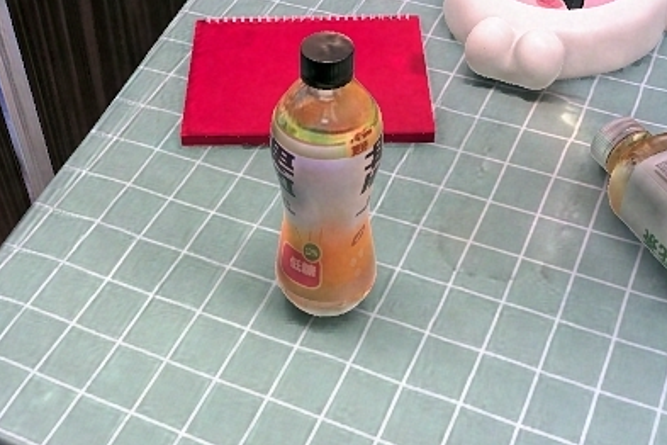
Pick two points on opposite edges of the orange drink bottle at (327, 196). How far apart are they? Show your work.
Physical span ≈ 5.5 cm
Edge pixels: (281, 196), (371, 196)
Apparent span = 371 - 281 = 90 px
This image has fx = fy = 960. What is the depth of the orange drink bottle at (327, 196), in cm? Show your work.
Distance = focal length * physical span / apparent span = 960 * 5.5 / 90 = 58.7 cm
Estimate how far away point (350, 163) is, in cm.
55.5
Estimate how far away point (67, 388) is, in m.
0.643
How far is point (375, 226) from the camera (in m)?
0.730
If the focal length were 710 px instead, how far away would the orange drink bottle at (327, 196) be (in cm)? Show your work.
Distance = focal length * physical span / apparent span = 710 * 5.5 / 90 = 43.4 cm
